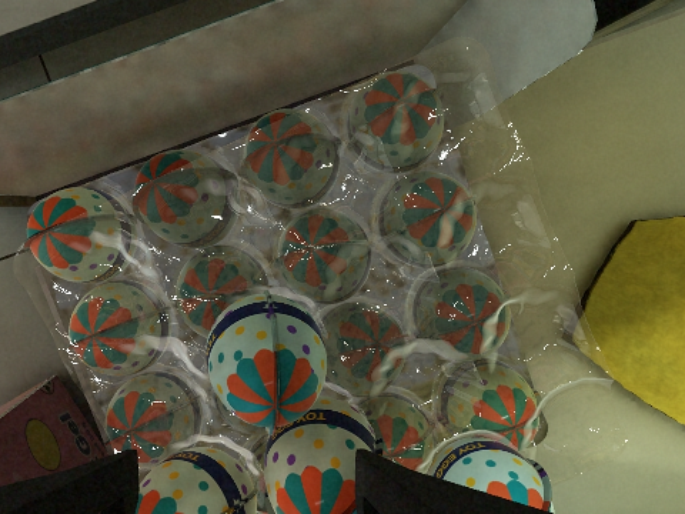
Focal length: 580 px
To point right at the spot at pixel (134, 0), I need to shift 6 cm left and 15 cm up.
The sideways and vertical offset from the gripper's axis to the spot at pixel (313, 490) is 2 cm right and 3 cm down.
The image puts the spot at pixel (134, 0) at a depth of 26 cm.
Looking down the gripper's axis, the fingertips are behind the toy egg at (287, 377) by 5 cm.
Measured from the camera, the spot at pixel (313, 490) is 20 cm away.
